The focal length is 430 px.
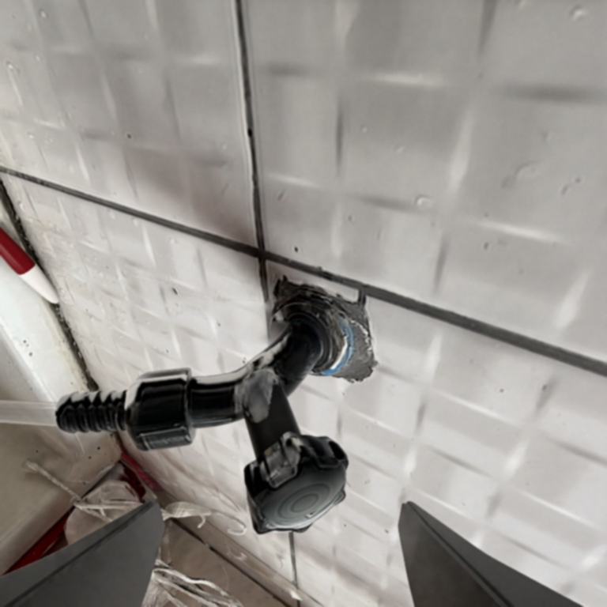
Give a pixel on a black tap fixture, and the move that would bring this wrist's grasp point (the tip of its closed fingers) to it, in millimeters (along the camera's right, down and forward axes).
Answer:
(309, 479), offset (8, -10, -2)

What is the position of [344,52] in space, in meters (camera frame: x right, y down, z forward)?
(0.011, -0.070, 0.120)

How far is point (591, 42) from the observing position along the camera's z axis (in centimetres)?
9.1

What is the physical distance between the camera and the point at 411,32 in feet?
0.355

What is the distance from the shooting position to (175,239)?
0.212m

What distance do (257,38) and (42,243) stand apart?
24.6 cm

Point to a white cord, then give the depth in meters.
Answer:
(214,586), 0.324 meters

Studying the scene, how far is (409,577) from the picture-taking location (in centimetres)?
10.6

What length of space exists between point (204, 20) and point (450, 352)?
0.457 feet

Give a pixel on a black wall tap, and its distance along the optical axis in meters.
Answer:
[307,346], 0.164 meters

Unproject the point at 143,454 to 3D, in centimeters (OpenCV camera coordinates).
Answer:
(-16.6, 15.6, 44.4)

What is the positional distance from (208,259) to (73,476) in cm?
34.4

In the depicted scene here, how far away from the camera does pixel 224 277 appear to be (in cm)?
20.6

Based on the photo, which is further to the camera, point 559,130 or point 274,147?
point 274,147

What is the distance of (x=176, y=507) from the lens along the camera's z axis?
0.369m

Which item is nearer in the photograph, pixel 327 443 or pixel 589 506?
pixel 327 443

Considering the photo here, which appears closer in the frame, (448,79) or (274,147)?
(448,79)

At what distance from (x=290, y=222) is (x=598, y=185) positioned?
0.097m

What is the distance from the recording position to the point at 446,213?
0.128m

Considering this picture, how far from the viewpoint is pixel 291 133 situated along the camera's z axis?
14.3 cm
